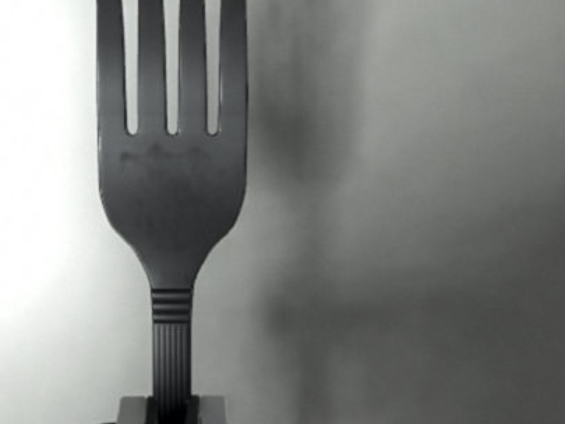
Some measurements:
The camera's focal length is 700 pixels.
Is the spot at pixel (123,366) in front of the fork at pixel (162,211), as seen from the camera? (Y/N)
N
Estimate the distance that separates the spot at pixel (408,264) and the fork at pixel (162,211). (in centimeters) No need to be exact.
Approximately 8 cm
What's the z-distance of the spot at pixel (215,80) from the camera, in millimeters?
Approximately 164 mm
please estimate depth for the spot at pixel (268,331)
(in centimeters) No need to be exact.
Approximately 18 cm
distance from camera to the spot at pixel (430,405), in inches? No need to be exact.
Approximately 7 in
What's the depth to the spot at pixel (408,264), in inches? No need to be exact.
Approximately 7 in
